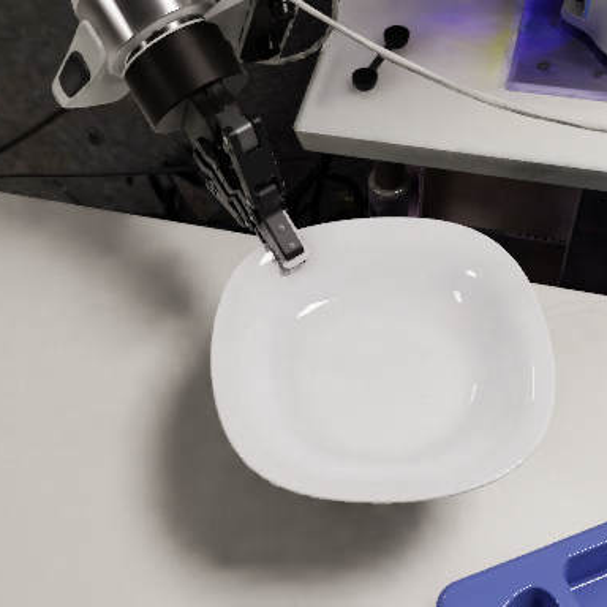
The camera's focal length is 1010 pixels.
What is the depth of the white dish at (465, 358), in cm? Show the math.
Actual size ≈ 21.0 cm
Opposite edges: (210, 370), (551, 350)
Apparent size = √((551 - 210)² + (370 - 350)²) = 342 px
Depth = focal length × actual size / apparent size = 1010 × 21.0 / 342 = 62.0 cm
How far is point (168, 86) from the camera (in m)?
0.670
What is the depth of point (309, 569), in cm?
68.8
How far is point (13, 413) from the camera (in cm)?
78.9
